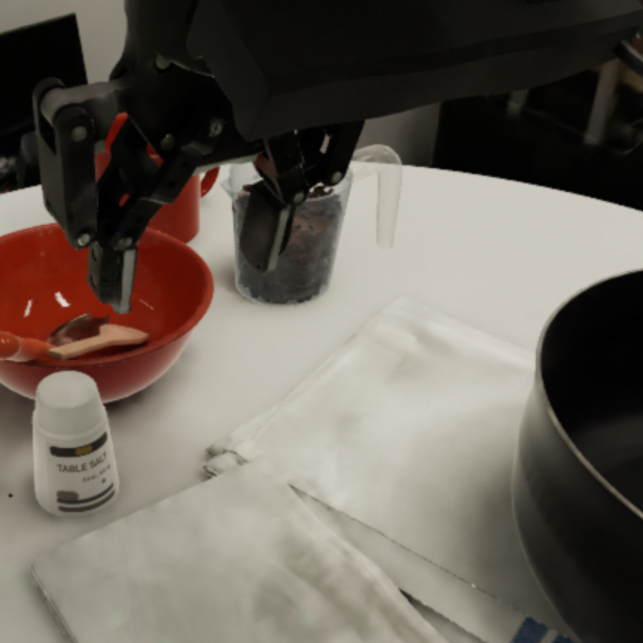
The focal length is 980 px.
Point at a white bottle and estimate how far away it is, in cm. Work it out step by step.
Position in the image: (94, 482)
Edges: (34, 465), (114, 460)
Apparent size = √((114 - 34)² + (465 - 460)²) = 80 px
Real size ≈ 4.0 cm
Distance from the camera = focal length × real size / apparent size = 980 × 4.0 / 80 = 49.0 cm
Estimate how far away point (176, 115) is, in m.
0.343
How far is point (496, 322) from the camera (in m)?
0.665
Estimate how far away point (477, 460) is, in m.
0.543
